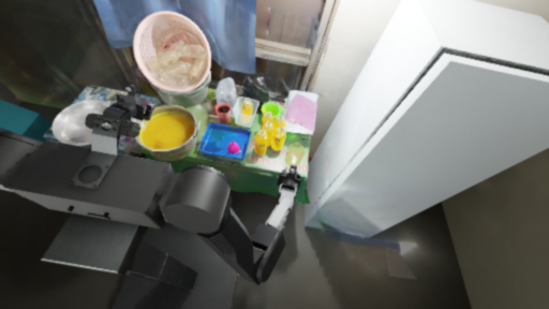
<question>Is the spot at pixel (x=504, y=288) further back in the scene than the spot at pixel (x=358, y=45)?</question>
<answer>yes</answer>
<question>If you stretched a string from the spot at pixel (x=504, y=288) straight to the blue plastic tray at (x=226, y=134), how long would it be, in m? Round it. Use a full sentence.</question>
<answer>The straight-line distance between the spot at pixel (x=504, y=288) and the blue plastic tray at (x=226, y=134) is 2.0 meters.</answer>
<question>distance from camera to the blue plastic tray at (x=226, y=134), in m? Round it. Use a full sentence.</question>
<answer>Seen from the camera, the blue plastic tray at (x=226, y=134) lies at a depth of 1.2 meters.</answer>
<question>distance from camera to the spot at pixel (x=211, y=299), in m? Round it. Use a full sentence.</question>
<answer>The spot at pixel (x=211, y=299) has a depth from the camera of 1.2 meters.</answer>
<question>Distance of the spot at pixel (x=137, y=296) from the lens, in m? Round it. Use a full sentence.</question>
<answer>The camera sees the spot at pixel (x=137, y=296) at a depth of 1.2 meters.</answer>
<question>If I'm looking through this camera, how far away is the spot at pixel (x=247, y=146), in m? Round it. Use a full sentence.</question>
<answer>Looking through the camera, the spot at pixel (x=247, y=146) is about 1.2 meters away.</answer>
